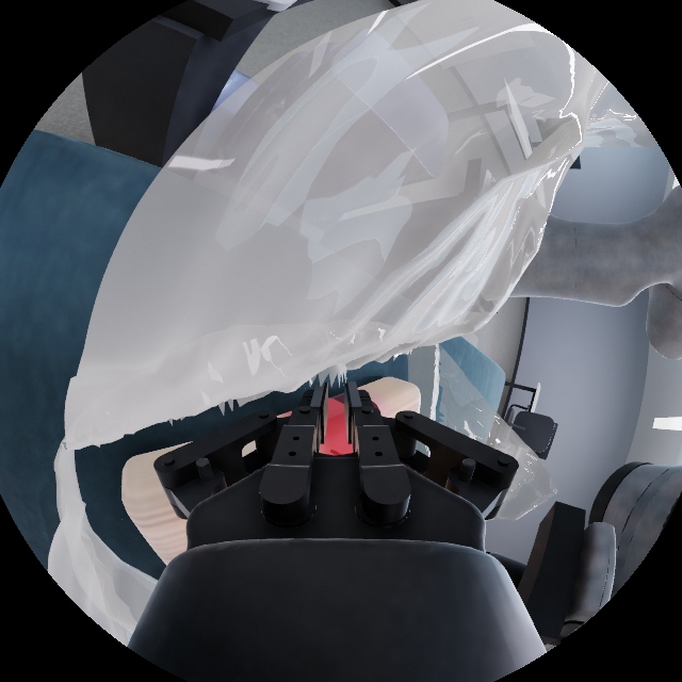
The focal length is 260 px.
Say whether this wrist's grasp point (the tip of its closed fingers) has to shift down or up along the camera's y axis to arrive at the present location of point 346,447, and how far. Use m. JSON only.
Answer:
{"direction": "down", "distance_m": 0.031}

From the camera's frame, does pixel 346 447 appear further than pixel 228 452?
Yes

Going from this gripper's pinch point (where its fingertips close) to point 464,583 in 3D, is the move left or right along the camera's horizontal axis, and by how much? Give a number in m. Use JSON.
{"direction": "right", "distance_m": 0.018}

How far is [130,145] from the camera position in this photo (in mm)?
188

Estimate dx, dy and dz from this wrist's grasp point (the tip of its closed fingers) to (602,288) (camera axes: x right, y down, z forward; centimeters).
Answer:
(31.7, -10.0, 3.7)

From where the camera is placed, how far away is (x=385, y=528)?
0.051 meters

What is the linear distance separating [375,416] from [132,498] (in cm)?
12.3

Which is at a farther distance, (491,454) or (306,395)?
(306,395)

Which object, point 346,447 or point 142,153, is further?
point 142,153

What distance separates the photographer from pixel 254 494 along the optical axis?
6.2cm

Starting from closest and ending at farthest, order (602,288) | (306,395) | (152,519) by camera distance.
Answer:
(152,519), (306,395), (602,288)

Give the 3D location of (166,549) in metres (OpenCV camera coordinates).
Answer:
(-0.091, 0.109, 0.081)

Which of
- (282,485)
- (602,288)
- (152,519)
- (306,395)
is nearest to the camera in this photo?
(282,485)

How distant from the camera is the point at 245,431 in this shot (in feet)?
0.309

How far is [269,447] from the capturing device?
0.345ft

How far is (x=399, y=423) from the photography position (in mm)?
105

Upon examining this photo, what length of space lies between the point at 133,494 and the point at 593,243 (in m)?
0.446

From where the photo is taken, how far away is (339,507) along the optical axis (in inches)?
2.33

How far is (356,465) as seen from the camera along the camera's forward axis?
0.078 metres

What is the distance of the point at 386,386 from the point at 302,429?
125mm

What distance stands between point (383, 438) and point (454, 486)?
31 millimetres

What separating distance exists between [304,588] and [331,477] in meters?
0.056

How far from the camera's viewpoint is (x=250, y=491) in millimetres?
63

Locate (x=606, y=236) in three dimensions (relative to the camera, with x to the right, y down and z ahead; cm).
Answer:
(31.4, -12.4, 16.7)

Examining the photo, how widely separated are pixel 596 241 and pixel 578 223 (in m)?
0.042

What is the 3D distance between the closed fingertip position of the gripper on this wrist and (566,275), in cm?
31.0

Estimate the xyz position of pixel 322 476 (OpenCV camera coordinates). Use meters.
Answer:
(-0.006, 0.042, 0.072)
